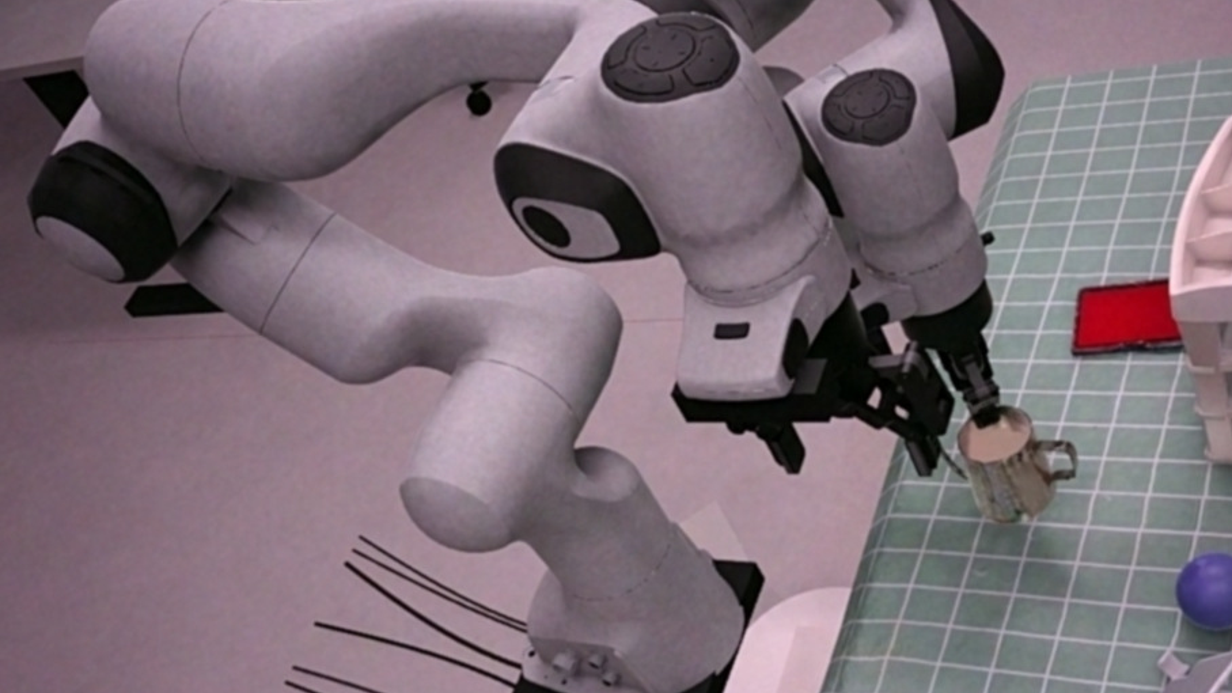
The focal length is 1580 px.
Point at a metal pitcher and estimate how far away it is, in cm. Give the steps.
Pixel: (1000, 468)
Edges: (964, 422), (1052, 501)
Size in the image = sqrt((1052 - 964)^2 + (501 - 422)^2) = 118 px
Physical size ≈ 10.0 cm
Distance from the camera = focal length * physical size / size in the image = 1580 * 10.0 / 118 = 133.9 cm
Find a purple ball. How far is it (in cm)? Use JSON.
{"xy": [1217, 597], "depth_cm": 125.2}
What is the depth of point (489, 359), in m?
1.210
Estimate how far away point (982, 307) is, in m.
1.228
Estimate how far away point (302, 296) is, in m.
1.166
